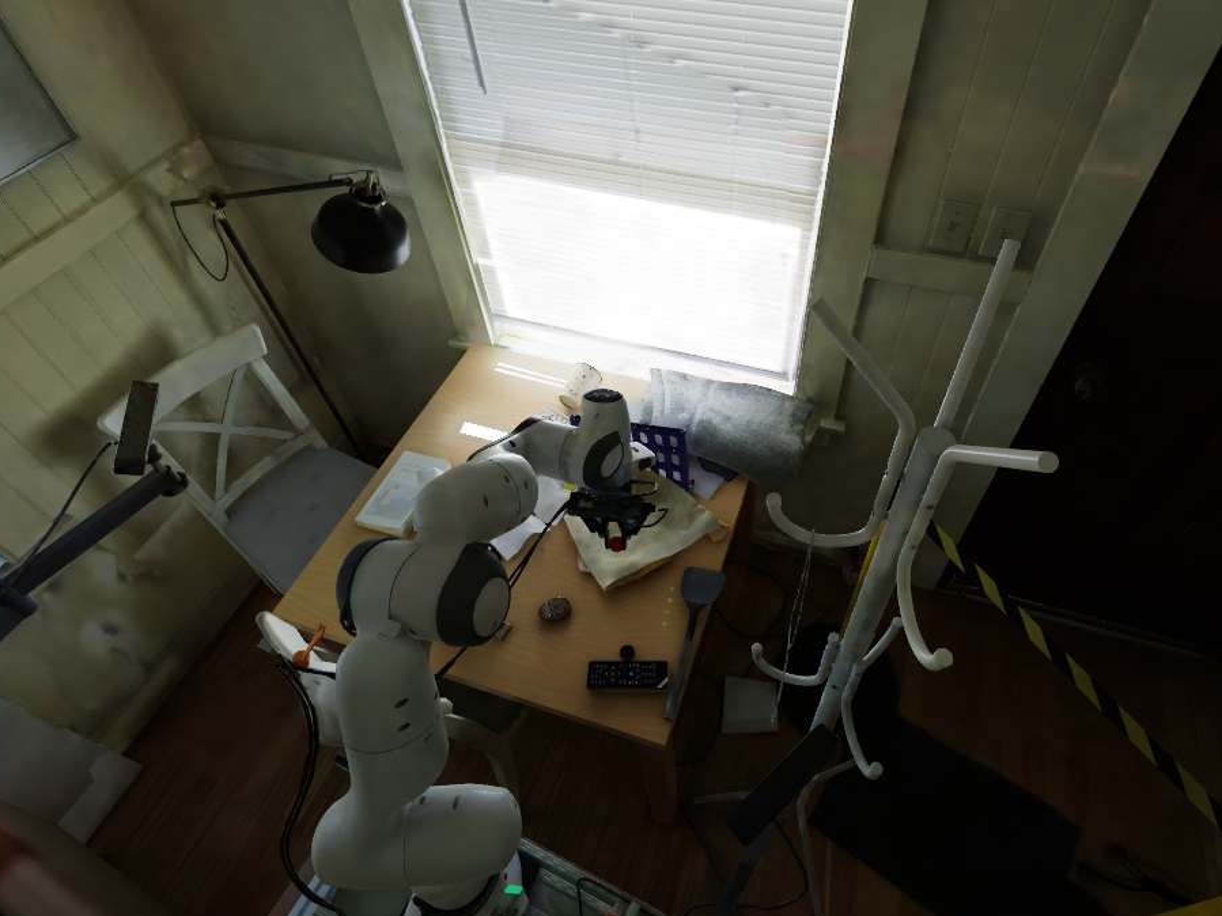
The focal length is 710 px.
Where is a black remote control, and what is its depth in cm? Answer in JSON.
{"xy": [608, 672], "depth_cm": 140.8}
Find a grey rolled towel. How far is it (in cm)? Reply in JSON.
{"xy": [737, 430], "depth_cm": 175.1}
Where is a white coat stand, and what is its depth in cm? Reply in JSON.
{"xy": [926, 484], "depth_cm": 74.5}
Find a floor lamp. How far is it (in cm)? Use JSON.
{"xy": [343, 235], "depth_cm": 151.3}
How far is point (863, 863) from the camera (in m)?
1.84
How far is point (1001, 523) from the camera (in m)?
2.05
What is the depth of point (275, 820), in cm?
192.9
